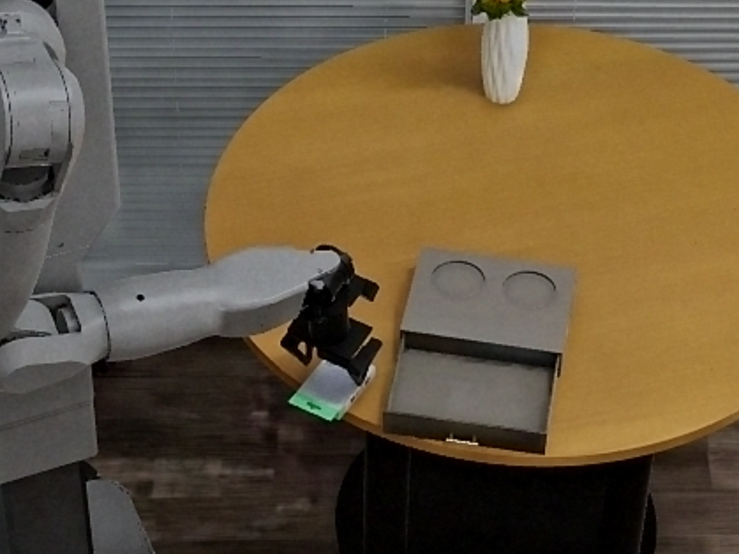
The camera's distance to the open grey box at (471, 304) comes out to 3.24 metres.
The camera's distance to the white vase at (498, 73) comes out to 3.61 metres.
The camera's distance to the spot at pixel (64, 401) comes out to 3.06 metres.
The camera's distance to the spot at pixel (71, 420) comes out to 3.10 metres.
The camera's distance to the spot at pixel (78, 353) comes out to 2.83 metres.
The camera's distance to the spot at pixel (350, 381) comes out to 3.17 metres.
